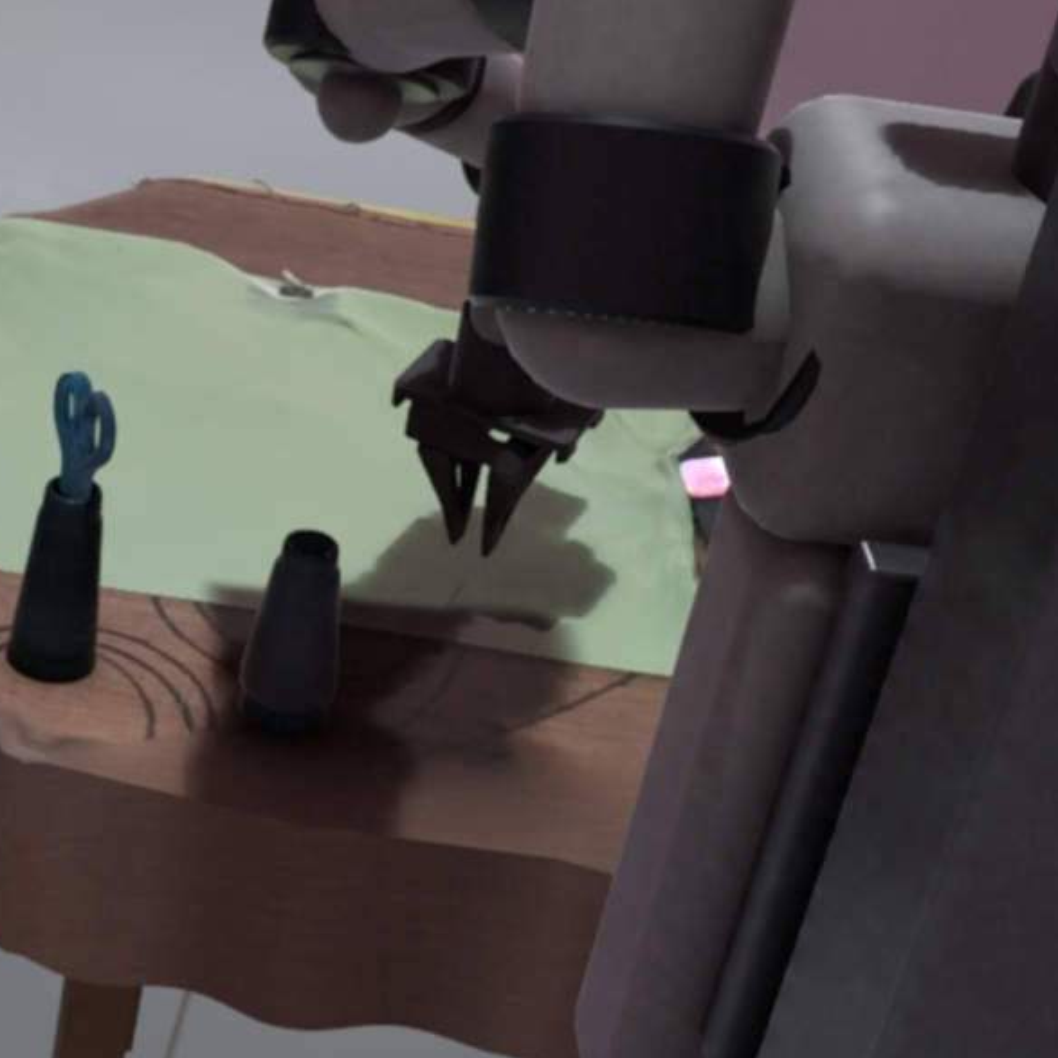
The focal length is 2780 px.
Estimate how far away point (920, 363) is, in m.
0.891
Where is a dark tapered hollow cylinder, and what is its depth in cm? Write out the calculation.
Pixel: (283, 682)
Edge pixels: (285, 736), (297, 530)
Size in the image = √((297 − 285)² + (736 − 530)²) = 206 px
Physical size ≈ 10.9 cm
Distance = focal length × physical size ÷ size in the image = 2780 × 10.9 ÷ 206 = 147.1 cm
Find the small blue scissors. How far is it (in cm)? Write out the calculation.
Pixel: (72, 433)
Edge pixels: (85, 373), (85, 500)
Size in the image = 500 − 373 = 127 px
Physical size ≈ 6.5 cm
Distance = focal length × physical size ÷ size in the image = 2780 × 6.5 ÷ 127 = 142.3 cm
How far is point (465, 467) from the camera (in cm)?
153.8
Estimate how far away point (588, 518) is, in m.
1.650
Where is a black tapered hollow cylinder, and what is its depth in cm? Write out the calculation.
Pixel: (63, 656)
Edge pixels: (49, 684), (59, 482)
Size in the image = √((59 − 49)² + (684 − 482)²) = 202 px
Physical size ≈ 10.5 cm
Distance = focal length × physical size ÷ size in the image = 2780 × 10.5 ÷ 202 = 144.5 cm
